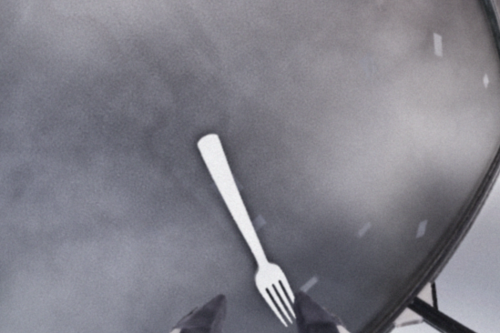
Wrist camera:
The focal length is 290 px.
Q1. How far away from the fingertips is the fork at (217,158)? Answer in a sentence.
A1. The fingertips are 11.0 cm from the fork.

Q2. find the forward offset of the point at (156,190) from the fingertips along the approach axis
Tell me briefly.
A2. Roughly 8.7 cm ahead of the tips.

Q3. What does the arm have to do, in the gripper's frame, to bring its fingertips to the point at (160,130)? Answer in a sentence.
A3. It's 6.7 cm to the left, 4.8 cm up and 9.7 cm forward.

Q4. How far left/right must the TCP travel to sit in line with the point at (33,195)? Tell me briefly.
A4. From here, 15.7 cm to the left.

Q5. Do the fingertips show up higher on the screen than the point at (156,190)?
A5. No.

